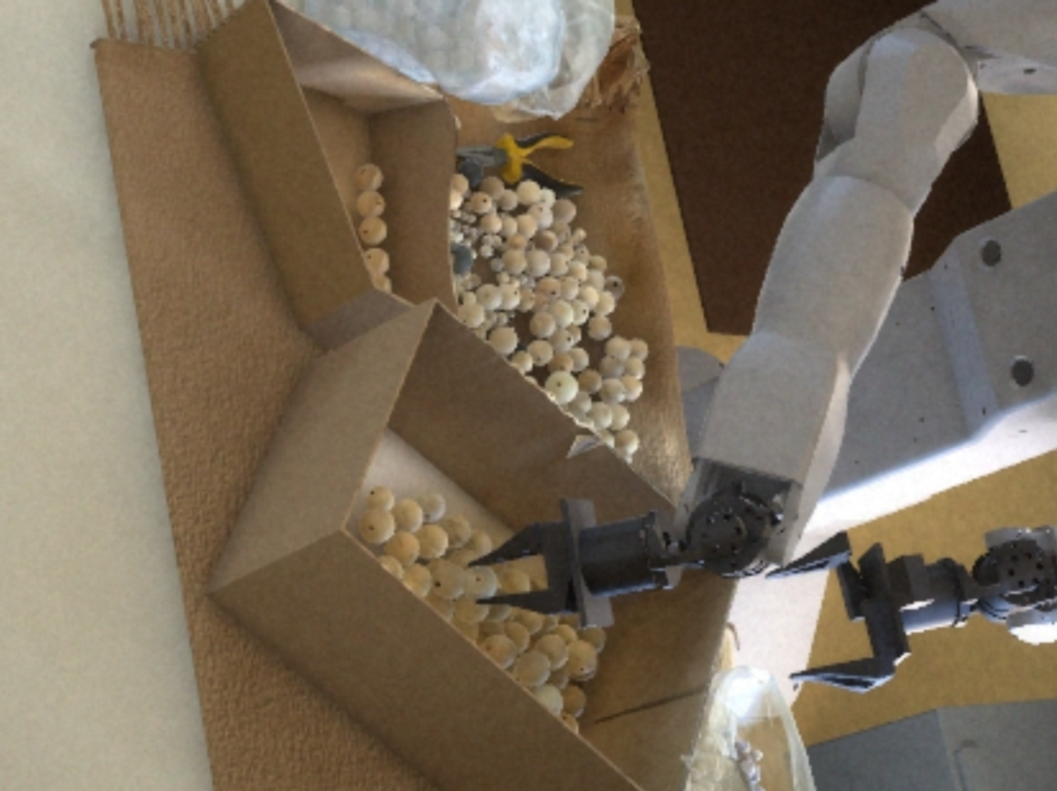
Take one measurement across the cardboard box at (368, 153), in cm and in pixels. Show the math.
Real span ≈ 19.6 cm
Edge pixels: (248, 200), (454, 120)
Span in the image = √((454 - 248)² + (200 - 120)²) = 221 px
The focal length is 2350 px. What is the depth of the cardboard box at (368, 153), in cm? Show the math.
Depth = focal length × real span / span in the image = 2350 × 19.6 / 221 = 208.4 cm
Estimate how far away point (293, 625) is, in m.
1.842
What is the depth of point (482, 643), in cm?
199.7
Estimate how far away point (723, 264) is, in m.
3.716
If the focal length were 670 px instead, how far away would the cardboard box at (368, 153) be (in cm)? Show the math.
Depth = focal length × real span / span in the image = 670 × 19.6 / 221 = 59.4 cm
